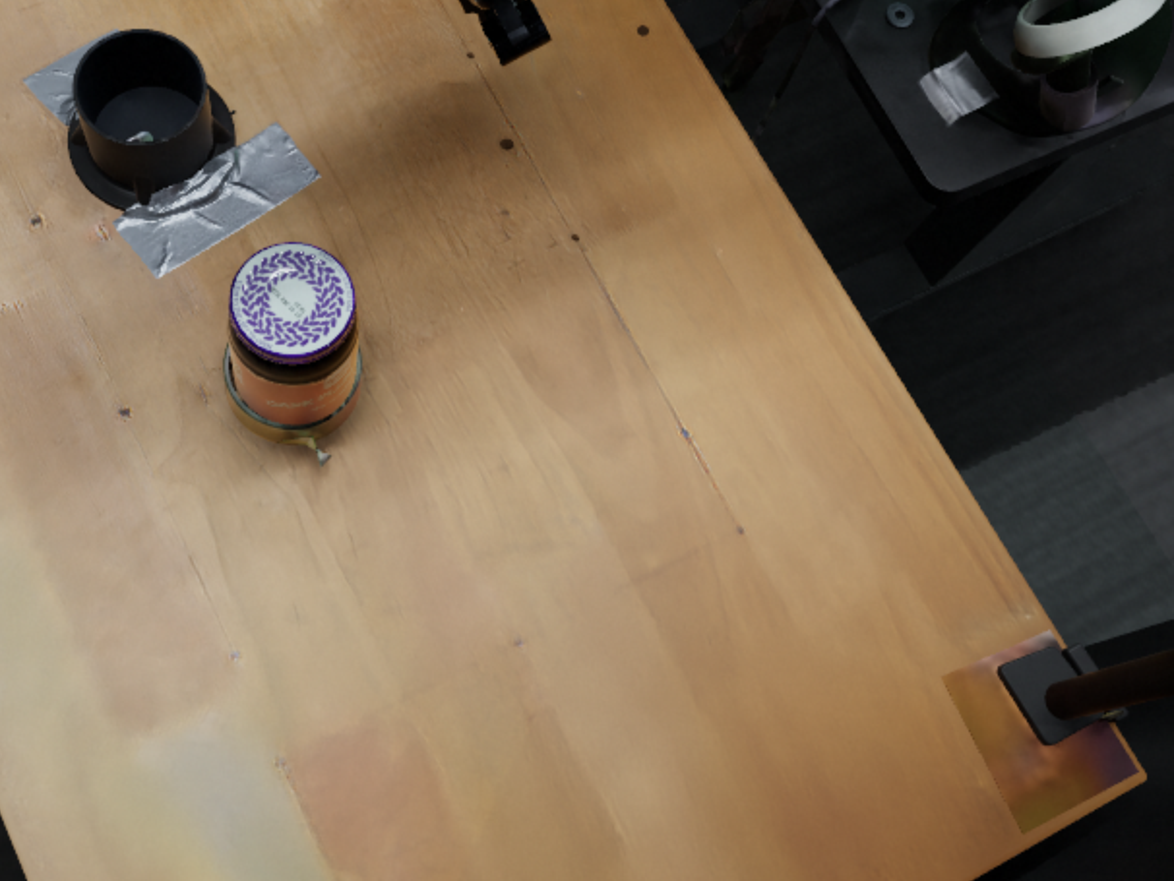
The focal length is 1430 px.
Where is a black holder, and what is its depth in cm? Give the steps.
Location: (105, 88)
Edge pixels: (89, 48), (183, 181)
Span in pixels = √((183 − 89)² + (181 − 48)²) = 163 px
Actual span ≈ 9.6 cm
Depth = focal length × actual span / span in pixels = 1430 × 9.6 / 163 = 84.2 cm
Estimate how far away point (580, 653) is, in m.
0.829
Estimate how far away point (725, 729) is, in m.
0.822
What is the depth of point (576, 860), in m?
0.791
